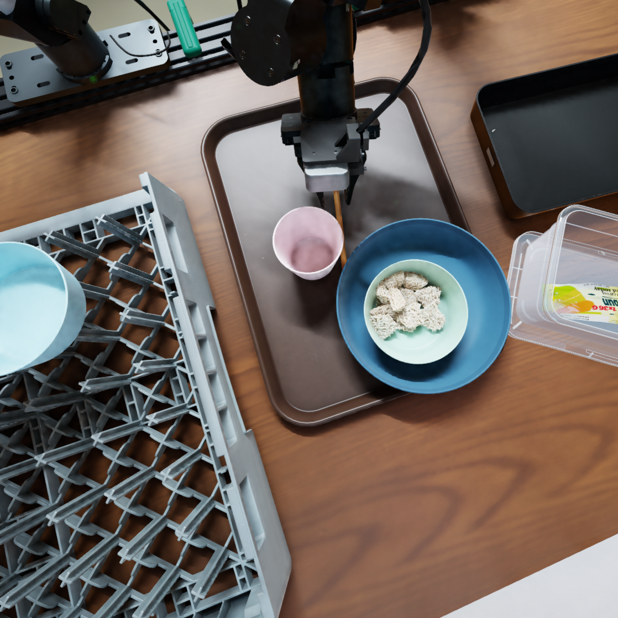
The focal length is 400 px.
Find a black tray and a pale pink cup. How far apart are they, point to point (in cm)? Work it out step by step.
Black tray: pixel (584, 153), depth ≈ 55.6 cm
Pale pink cup: pixel (303, 253), depth ≈ 50.7 cm
Gap across the image ≈ 41.3 cm
Depth gap = 55.6 − 50.7 = 4.9 cm
Total distance = √(gap across the image² + depth gap²) = √(41.3² + 4.9²) = 41.6 cm
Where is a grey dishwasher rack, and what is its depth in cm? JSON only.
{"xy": [252, 615], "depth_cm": 38.5}
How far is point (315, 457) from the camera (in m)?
0.470
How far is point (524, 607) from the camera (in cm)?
41.5
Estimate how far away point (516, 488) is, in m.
0.473
